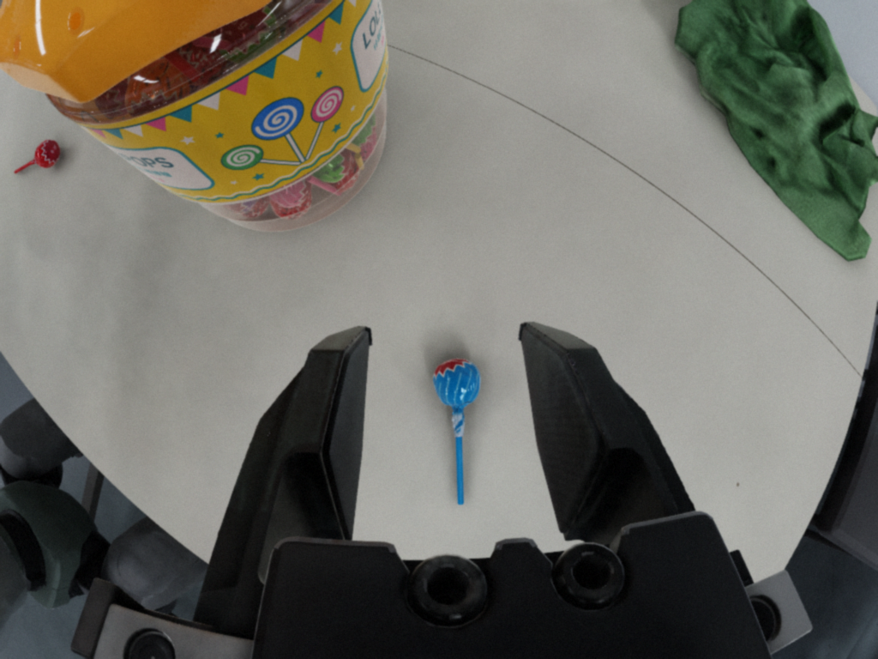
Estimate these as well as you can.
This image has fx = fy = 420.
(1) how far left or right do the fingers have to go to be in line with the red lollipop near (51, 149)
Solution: Probably 34.5 cm to the left.
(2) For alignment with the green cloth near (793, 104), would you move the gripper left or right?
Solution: Right, as far as I can tell.
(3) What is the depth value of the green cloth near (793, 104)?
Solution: I'd estimate 22.8 cm.
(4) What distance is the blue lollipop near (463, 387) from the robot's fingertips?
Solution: About 12.0 cm.
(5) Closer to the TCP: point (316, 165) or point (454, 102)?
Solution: Point (316, 165).
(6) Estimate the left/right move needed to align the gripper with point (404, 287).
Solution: Roughly 1.7 cm to the left for point (404, 287).
